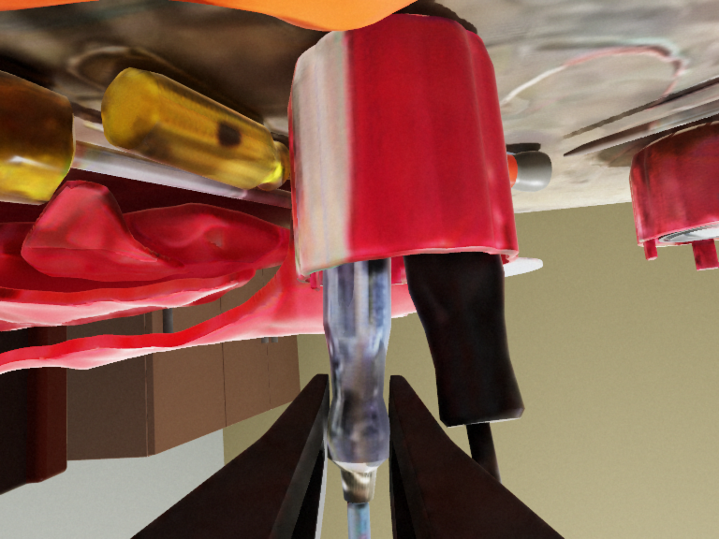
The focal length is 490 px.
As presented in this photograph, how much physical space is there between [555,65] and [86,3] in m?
0.106

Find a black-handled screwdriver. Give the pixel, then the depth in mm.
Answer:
[468,284], 94 mm

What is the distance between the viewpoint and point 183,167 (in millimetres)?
117

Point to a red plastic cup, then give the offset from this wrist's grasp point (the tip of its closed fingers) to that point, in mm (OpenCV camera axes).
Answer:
[360, 161], offset (0, -50, -24)

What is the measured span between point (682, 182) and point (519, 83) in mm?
81

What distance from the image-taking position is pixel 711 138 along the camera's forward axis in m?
0.166

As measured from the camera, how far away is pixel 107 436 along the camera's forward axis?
1201 millimetres

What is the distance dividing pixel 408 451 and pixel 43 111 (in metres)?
0.099

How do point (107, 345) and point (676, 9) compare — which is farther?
point (107, 345)

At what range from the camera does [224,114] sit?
0.395ft

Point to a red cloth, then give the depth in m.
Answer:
(123, 270), 0.170 m

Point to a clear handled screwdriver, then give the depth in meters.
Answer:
(359,444), 0.105 meters

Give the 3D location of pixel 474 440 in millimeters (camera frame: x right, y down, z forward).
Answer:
(21, 32, 91)

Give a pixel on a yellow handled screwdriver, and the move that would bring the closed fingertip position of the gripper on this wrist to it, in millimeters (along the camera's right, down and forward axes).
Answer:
(157,107), offset (-42, -64, -15)

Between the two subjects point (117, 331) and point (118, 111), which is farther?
point (117, 331)

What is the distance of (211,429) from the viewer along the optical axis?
4.709ft

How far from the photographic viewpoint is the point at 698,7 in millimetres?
106

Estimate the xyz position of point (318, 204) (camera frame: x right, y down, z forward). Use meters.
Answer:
(-0.008, -0.013, 0.098)

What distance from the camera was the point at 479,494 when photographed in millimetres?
63

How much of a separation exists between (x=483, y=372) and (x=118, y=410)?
4.317 ft

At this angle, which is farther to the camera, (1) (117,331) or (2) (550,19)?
(1) (117,331)

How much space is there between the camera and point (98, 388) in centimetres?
122.3
